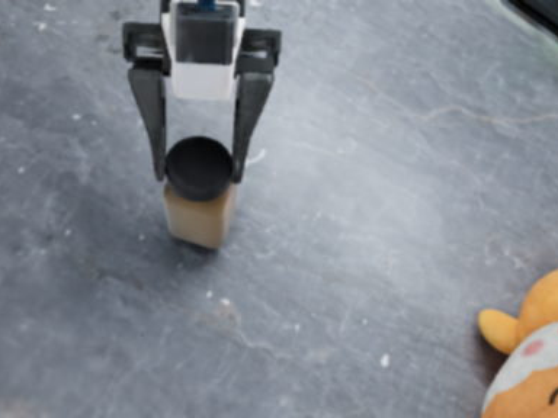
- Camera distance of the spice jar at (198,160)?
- I'd estimate 0.485 m.
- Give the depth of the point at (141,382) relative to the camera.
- 0.518 m or so.
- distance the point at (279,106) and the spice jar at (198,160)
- ~0.190 m
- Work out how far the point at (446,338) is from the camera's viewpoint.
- 0.561 m from the camera.
